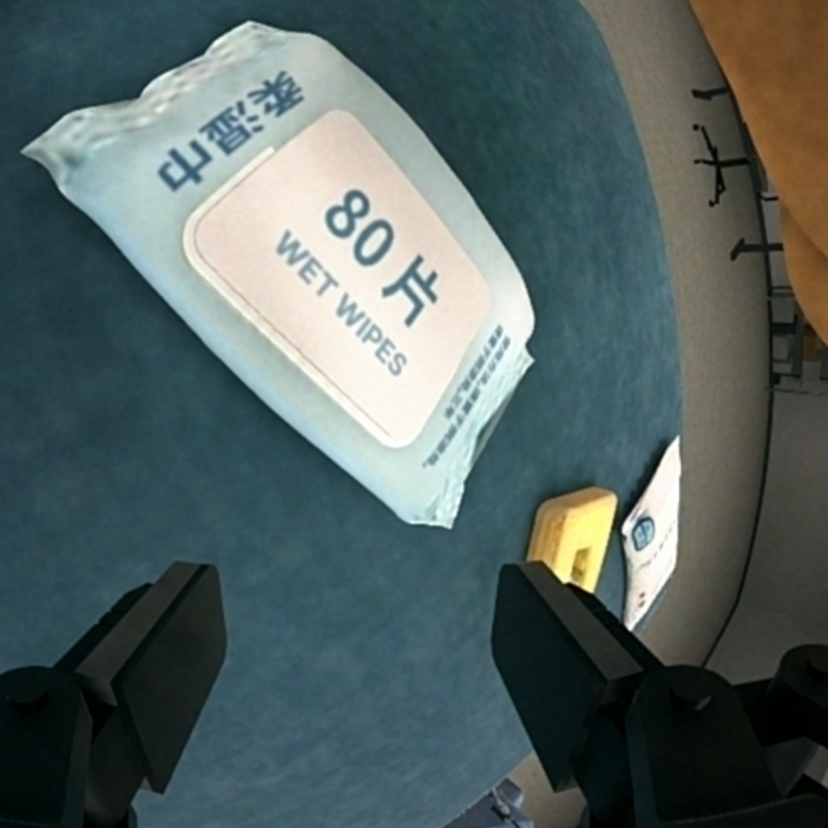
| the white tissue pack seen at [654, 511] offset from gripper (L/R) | 265 mm right |
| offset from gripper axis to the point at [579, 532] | 143 mm right; 67 mm down |
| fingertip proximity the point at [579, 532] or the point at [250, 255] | The point at [250, 255] |
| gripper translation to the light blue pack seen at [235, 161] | 33 mm left; 99 mm up; 44 mm forward |
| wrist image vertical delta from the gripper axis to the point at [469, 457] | 3 mm up |
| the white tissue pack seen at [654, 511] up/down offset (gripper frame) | 92 mm down |
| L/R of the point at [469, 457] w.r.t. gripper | Right |
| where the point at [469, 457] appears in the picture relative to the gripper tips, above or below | Above |
